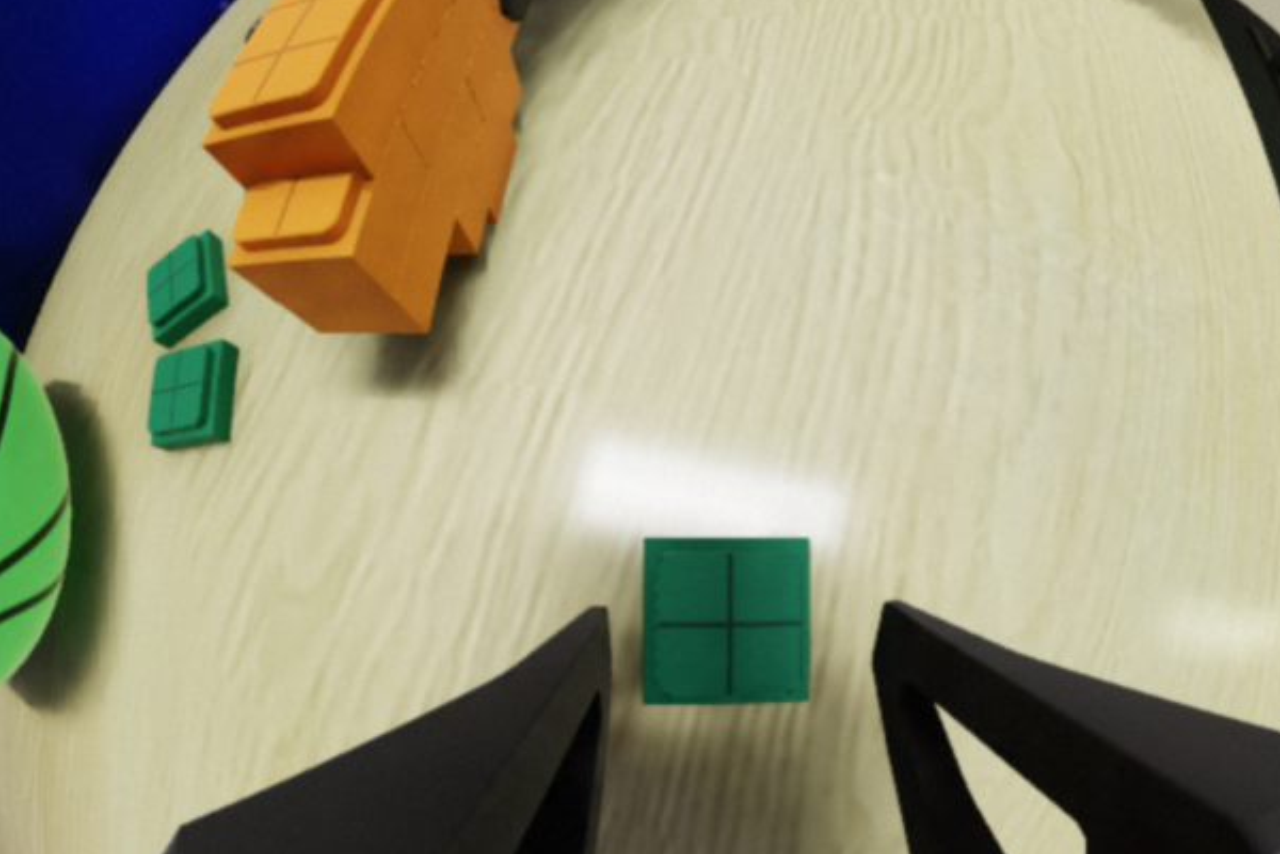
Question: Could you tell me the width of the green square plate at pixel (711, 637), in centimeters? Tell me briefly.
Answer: The green square plate at pixel (711, 637) measures 3.2 centimeters across.

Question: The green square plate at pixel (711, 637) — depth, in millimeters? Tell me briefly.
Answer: The green square plate at pixel (711, 637) is at a depth of 103 millimeters.

